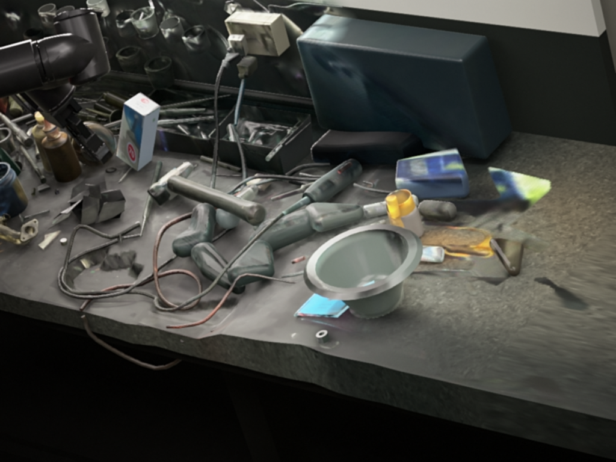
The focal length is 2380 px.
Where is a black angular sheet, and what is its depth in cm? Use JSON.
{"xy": [94, 197], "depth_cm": 461.1}
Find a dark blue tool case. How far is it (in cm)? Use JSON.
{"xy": [458, 103], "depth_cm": 428.7}
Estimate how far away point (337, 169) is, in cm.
444.2
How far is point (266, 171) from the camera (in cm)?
459.3
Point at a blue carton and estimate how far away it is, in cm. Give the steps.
Position in the image: (448, 171)
Opposite edges: (396, 185), (466, 171)
Span in the image = √((466 − 396)² + (185 − 171)²) = 71 px
Physical span ≈ 13.3 cm
Depth = focal length × physical span ÷ span in the image = 2380 × 13.3 ÷ 71 = 445.8 cm
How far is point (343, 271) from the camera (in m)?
4.10
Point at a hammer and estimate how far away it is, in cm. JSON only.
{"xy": [235, 206], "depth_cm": 435.9}
